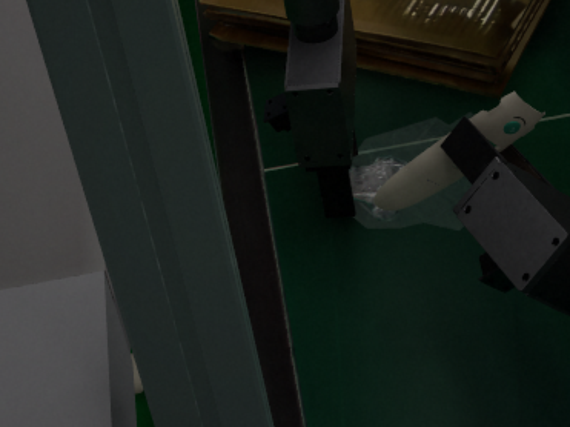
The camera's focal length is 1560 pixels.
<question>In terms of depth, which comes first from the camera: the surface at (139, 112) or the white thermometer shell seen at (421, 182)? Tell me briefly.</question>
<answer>Looks like the surface at (139, 112).</answer>
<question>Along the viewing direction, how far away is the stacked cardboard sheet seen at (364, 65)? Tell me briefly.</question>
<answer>Close to 147.9 cm.</answer>
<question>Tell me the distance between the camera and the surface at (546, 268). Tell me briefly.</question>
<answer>Roughly 88.8 cm.</answer>
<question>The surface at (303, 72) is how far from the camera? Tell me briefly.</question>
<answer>The surface at (303, 72) sits about 121.8 cm away.</answer>
